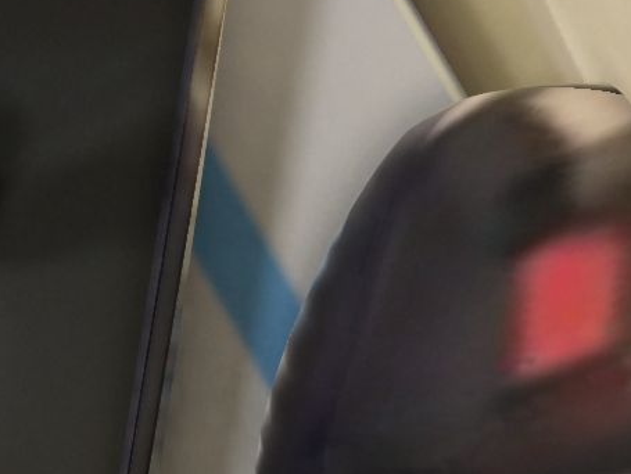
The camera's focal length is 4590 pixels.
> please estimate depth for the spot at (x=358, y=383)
It's about 48.0cm away.
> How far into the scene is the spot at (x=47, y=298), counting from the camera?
Its depth is about 47.8cm.
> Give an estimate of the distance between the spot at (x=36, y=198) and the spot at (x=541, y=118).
Roughly 5.4cm in a straight line.
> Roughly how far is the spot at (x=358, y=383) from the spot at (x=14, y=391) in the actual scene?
roughly 3.6cm
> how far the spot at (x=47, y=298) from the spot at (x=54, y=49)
They're about 2.6cm apart.
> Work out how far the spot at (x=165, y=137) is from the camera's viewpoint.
It's about 47.9cm away.
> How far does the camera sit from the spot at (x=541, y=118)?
The camera is 48.2cm from the spot at (x=541, y=118).
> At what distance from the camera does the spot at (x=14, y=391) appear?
About 47.7cm.
